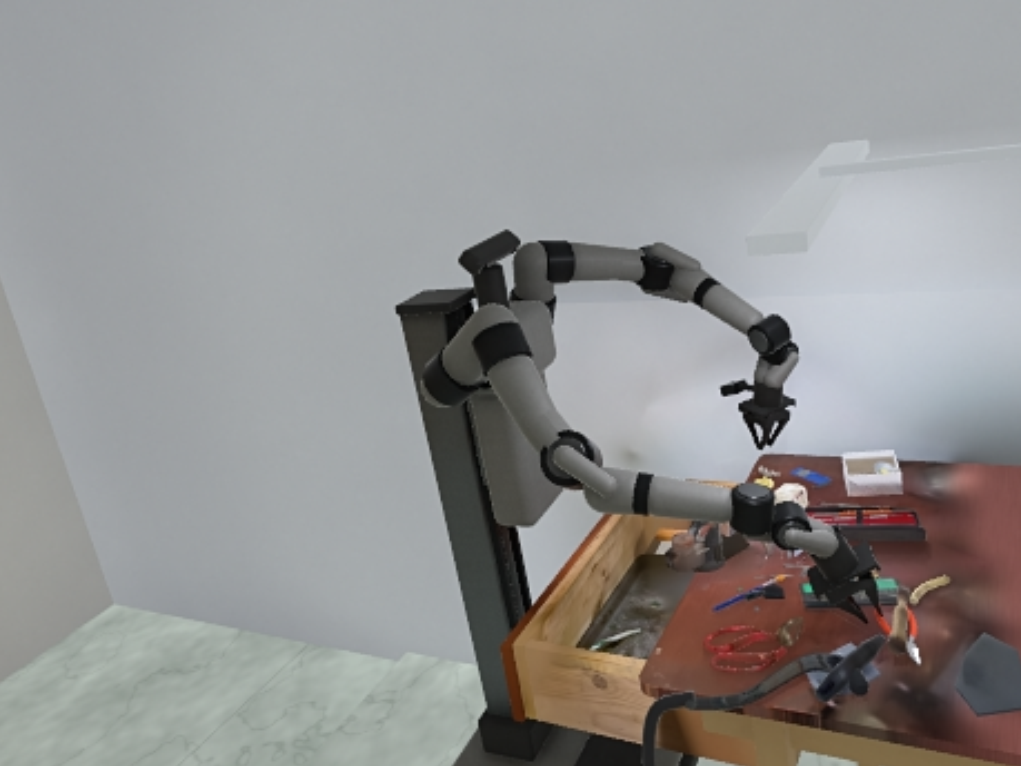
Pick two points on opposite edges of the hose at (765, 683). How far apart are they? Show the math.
Physical size ≈ 21.6 cm
Edges: (698, 710), (840, 655)
Apparent size = √((840 − 698)² + (710 − 655)²) = 152 px
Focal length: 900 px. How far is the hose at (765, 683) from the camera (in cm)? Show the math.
Depth = focal length × physical size / apparent size = 900 × 21.6 / 152 = 127.9 cm
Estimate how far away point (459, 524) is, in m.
1.84
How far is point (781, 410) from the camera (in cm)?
176.9
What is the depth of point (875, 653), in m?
1.26
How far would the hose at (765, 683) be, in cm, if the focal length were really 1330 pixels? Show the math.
Depth = focal length × physical size / apparent size = 1330 × 21.6 / 152 = 189.0 cm
